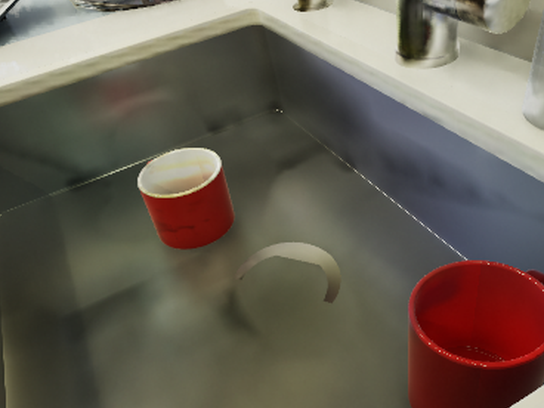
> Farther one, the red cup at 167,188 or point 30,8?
point 30,8
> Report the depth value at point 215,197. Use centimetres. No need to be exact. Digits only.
51
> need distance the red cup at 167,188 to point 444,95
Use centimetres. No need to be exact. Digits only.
31
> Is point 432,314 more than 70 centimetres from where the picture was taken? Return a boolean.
false
